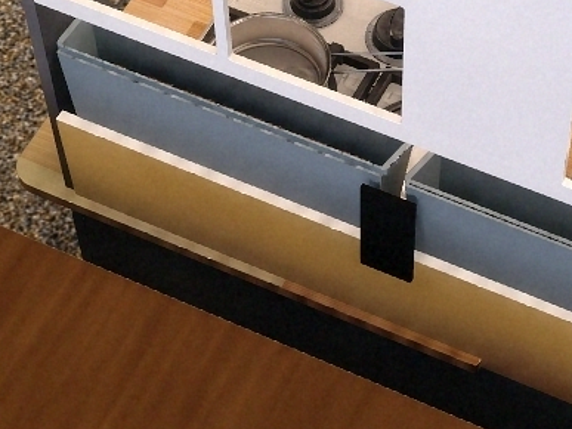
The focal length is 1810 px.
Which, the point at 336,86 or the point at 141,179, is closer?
the point at 141,179

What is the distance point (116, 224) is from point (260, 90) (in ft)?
0.638

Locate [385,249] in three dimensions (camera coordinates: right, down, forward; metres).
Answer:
(0.066, 0.023, 1.198)

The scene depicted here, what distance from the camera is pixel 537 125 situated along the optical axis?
102.7 cm

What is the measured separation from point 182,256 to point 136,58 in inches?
7.05

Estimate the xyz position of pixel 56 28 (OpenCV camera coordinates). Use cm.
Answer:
(-15.5, -12.6, 122.3)

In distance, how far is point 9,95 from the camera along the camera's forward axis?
208.2 centimetres

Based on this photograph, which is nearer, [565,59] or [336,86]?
[565,59]

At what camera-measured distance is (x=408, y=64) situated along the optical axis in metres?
1.039

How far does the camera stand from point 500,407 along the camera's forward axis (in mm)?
1313

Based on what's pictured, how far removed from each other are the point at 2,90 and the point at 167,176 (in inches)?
33.99

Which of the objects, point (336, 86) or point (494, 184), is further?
point (336, 86)

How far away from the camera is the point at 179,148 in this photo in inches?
48.95

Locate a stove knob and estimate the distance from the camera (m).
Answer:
(306, 6), 1.418 m

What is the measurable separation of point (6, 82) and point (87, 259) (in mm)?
699

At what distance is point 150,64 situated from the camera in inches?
49.19

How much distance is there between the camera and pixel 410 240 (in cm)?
117.4

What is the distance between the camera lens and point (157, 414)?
1085 mm
